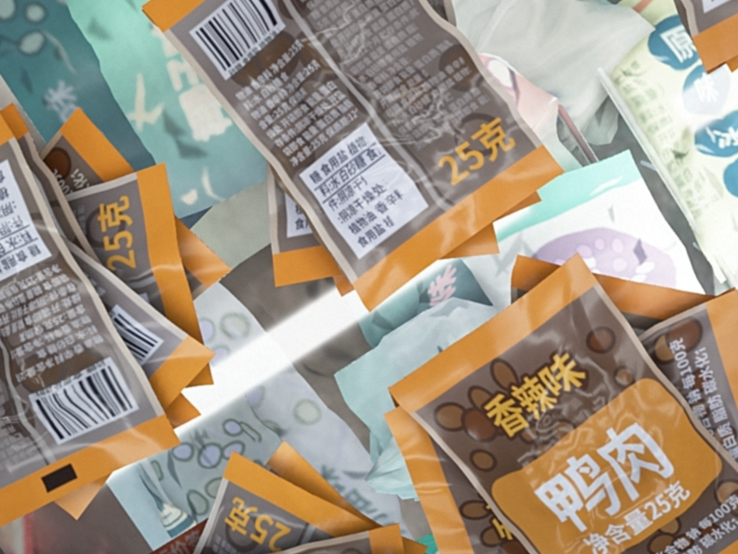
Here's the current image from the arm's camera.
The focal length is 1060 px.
<question>If I'm looking through this camera, how far away is the packet at (609, 486)?
a: 0.177 metres
b: 0.328 metres</question>
<answer>b</answer>
<question>How far apart, point to point, are the packet at (609, 486) and the point at (279, 231)?
a: 0.131 metres
b: 0.063 metres</question>
<answer>a</answer>
<question>Estimate the distance that separates the point at (341, 17) and the point at (522, 366).
a: 0.061 metres
b: 0.016 metres
c: 0.117 metres
d: 0.032 metres</question>
<answer>c</answer>
<question>At what distance from the camera does the point at (341, 17) appear?
a: 0.302 metres
b: 0.503 metres</question>
<answer>a</answer>
<question>Give me the depth of the point at (101, 270).
a: 0.332 metres
b: 0.503 metres
c: 0.145 metres
d: 0.219 metres</question>
<answer>a</answer>
<question>I want to know how far the point at (522, 366) is from the camera.
a: 0.323 metres
b: 0.160 metres
c: 1.322 metres
d: 0.654 metres</question>
<answer>a</answer>
<question>From the camera, how far is the point at (634, 363)?
a: 0.317 metres
b: 0.588 metres</question>
<answer>a</answer>
<question>What's the as-the-crow-flies distance from the point at (458, 165) to the point at (101, 270)?
a: 0.228 metres
b: 0.116 metres</question>
<answer>b</answer>
